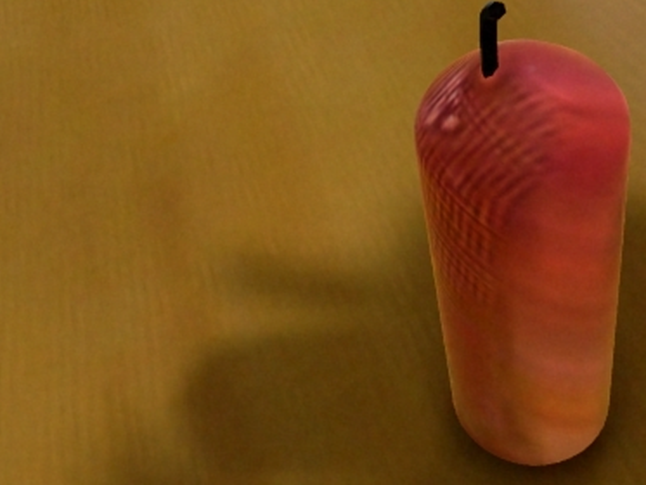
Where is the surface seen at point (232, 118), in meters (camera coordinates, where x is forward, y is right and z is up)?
(0.234, -0.021, 0.029)

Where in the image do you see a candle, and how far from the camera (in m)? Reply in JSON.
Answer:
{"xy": [556, 238], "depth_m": 0.124}

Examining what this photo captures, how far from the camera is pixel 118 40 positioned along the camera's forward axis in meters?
0.257

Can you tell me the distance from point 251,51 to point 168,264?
64mm

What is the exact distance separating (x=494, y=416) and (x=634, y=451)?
1.06 inches

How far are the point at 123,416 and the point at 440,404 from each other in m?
0.059

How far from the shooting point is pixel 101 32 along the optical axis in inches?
10.25

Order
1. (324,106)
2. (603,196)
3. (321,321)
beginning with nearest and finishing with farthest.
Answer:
(603,196) → (321,321) → (324,106)

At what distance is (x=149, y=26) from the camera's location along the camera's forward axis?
0.258 metres

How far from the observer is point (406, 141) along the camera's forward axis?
221 mm

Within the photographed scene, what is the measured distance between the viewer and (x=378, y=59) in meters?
0.237

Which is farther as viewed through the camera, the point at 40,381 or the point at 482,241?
the point at 40,381

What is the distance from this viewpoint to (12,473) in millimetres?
189

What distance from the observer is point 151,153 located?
23.2 cm

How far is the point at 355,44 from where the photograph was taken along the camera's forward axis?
24.1 centimetres

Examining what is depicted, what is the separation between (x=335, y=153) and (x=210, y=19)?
59 mm

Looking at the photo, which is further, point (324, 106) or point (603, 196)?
point (324, 106)

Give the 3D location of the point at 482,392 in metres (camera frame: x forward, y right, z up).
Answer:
(0.160, 0.024, -0.023)
